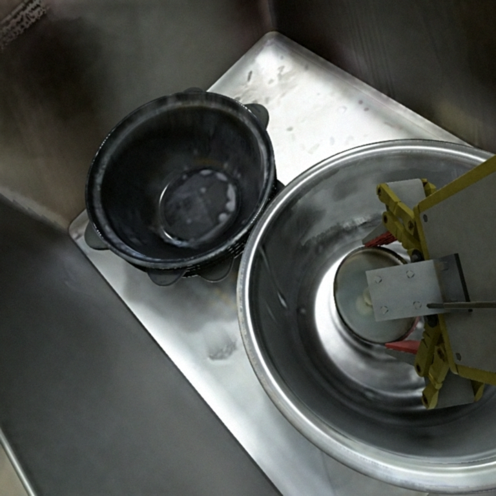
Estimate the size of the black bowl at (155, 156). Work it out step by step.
Real size: about 19.6 cm
Opposite edges: (86, 178), (273, 181)
Size in pixels = sqrt((273 - 86)^2 + (181 - 178)^2) = 187 px
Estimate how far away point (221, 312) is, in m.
0.419
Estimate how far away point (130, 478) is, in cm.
20.3
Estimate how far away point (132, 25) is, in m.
0.380
